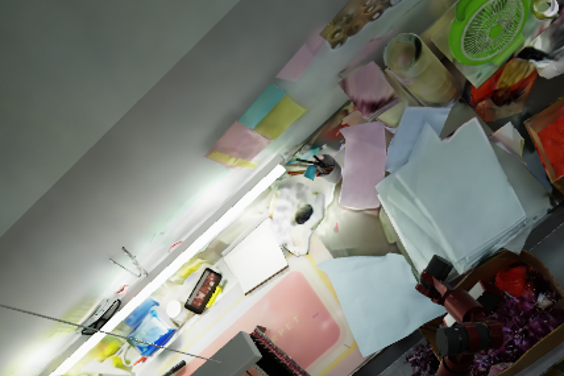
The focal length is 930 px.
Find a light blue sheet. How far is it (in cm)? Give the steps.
Position in the image: (381, 318)
Endpoints: (365, 256), (405, 336)
Apparent span = sqrt((405 - 365)^2 + (336 - 256)^2) = 89 px
True span ≈ 27.3 cm
Depth = focal length * true span / apparent span = 930 * 27.3 / 89 = 285.3 cm
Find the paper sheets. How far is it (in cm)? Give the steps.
Position in the image: (440, 197)
Endpoints: (403, 232), (495, 154)
Apparent span = sqrt((495 - 403)^2 + (232 - 154)^2) = 121 px
True span ≈ 33.9 cm
Depth = focal length * true span / apparent span = 930 * 33.9 / 121 = 260.6 cm
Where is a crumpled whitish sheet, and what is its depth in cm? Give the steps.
Position in the image: (294, 236)
Endpoints: (280, 245), (307, 186)
Apparent span = sqrt((307 - 280)^2 + (245 - 186)^2) = 65 px
True span ≈ 20.7 cm
Depth = focal length * true span / apparent span = 930 * 20.7 / 65 = 296.2 cm
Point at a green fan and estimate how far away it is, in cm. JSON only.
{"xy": [509, 37], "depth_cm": 254.8}
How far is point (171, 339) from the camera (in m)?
3.081
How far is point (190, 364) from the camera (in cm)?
301.2
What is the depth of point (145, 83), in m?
2.316
